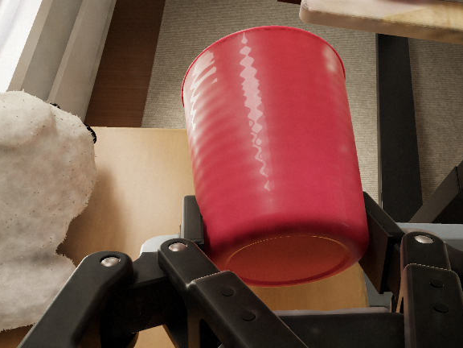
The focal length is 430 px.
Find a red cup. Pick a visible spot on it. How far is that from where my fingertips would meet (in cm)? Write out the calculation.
Where the fingertips would meet: at (271, 210), depth ≈ 17.5 cm
Red cup: at (308, 174), depth ≈ 13.2 cm
Forward = object depth - fingertip depth = 13.2 - 17.5 = -4.3 cm
Right of the fingertips ≈ 0.6 cm
Down from the fingertips ≈ -1.5 cm
Total distance = sqrt(forward^2 + right^2 + down^2) = sqrt((-4.3)^2 + 0.6^2 + (-1.5)^2) = 4.6 cm
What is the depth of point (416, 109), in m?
1.29
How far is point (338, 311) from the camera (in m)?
0.10
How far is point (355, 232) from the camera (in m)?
0.13
